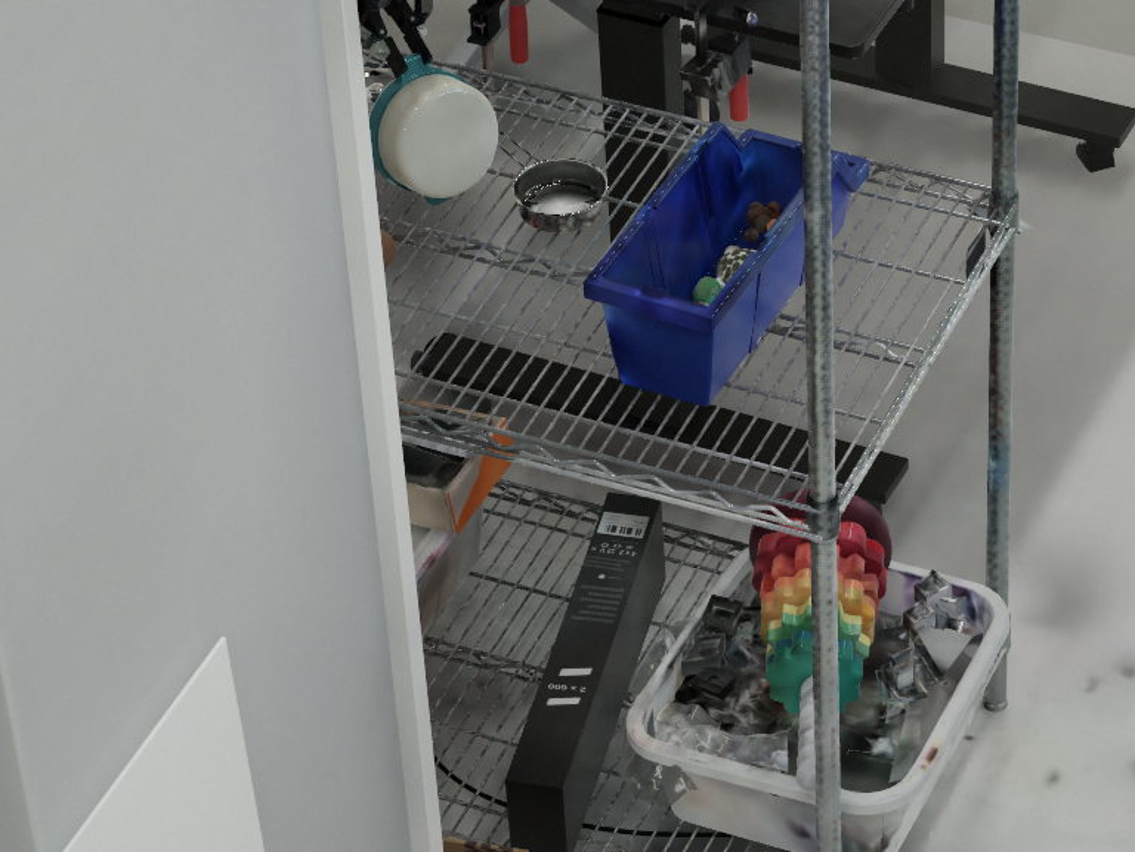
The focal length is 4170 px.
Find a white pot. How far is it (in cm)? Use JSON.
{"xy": [421, 132], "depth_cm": 415.1}
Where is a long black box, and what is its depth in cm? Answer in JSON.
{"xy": [568, 698], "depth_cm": 440.1}
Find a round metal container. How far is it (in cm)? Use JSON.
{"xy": [544, 190], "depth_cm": 430.4}
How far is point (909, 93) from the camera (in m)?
5.532
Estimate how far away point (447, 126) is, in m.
4.165
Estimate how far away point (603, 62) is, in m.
4.696
